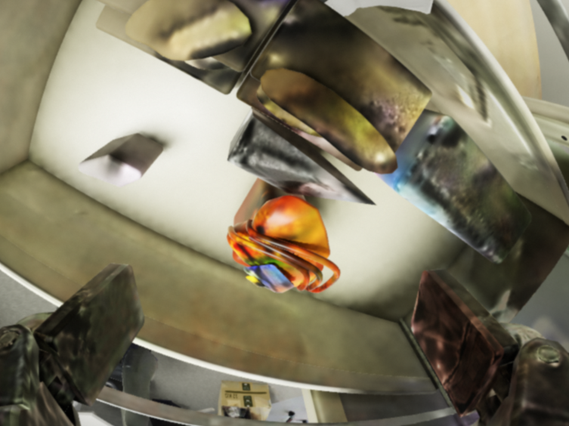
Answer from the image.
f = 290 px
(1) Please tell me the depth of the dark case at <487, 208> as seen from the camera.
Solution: about 255 millimeters
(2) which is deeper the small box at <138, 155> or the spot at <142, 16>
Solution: the small box at <138, 155>
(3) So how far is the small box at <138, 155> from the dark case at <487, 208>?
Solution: about 351 millimeters
